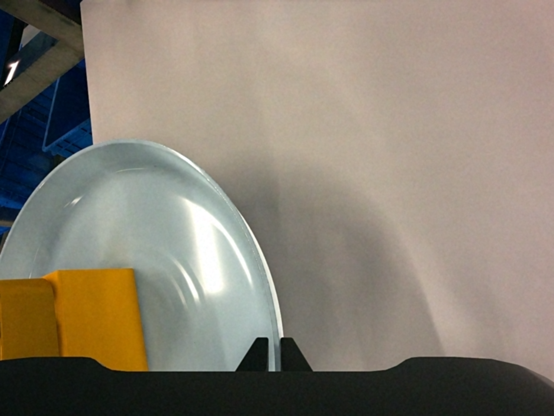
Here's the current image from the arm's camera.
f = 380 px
Work out which of the surface at (455, 239) and the surface at (294, 2) is closer to the camera.
the surface at (455, 239)

Quick one: depth of the surface at (529, 222)?
about 13.7 centimetres

Depth to the surface at (543, 184), please.
about 13.6 centimetres

Determine whether the surface at (9, 157) is located at a distance greater than 48 centimetres from the camera.
yep

Which is closer: the surface at (401, 324), the surface at (135, 196)?
the surface at (401, 324)

I want to know how far the surface at (529, 222) is from the surface at (455, 239).
about 2.5 centimetres

